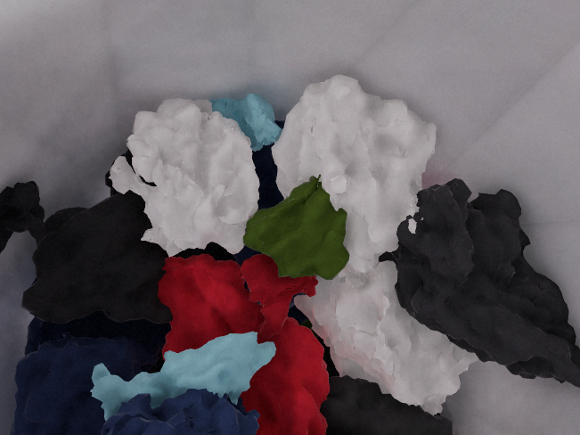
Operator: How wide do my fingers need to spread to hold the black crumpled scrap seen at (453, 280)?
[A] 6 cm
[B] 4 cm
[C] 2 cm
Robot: B
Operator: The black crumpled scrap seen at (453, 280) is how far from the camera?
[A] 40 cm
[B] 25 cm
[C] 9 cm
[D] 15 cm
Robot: D
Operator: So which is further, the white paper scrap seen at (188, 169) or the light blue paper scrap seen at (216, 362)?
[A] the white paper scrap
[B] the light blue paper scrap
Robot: A
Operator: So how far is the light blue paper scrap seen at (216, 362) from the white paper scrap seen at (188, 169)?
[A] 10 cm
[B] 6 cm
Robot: B
